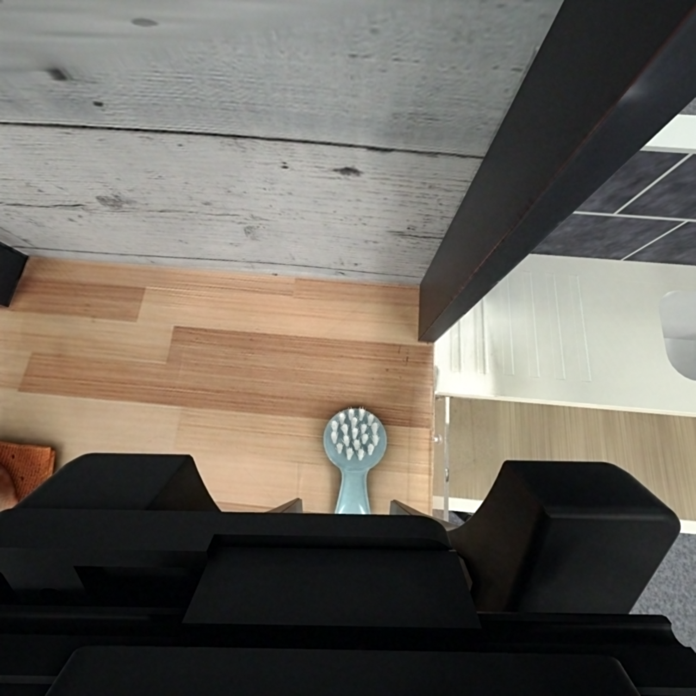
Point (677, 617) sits 0.681 meters from the camera.
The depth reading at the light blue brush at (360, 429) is 0.197 meters.
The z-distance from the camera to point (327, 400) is 0.215 meters.
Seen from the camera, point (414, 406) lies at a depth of 0.213 meters.
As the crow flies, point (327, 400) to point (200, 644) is 0.186 meters.
